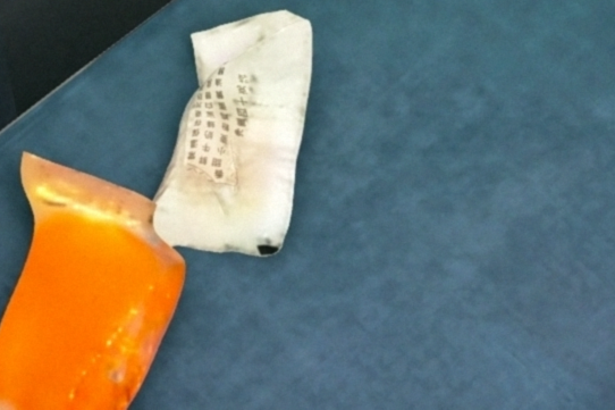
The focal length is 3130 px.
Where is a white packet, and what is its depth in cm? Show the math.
Position in the image: (261, 86)
Endpoints: (215, 251), (250, 17)
Size in pixels = √((250 - 215)² + (251 - 17)²) = 237 px
Physical size ≈ 11.6 cm
Distance from the camera = focal length × physical size / size in pixels = 3130 × 11.6 / 237 = 153.2 cm
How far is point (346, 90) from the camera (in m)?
1.511
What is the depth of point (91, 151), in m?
1.492
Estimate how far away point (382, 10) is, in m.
1.533
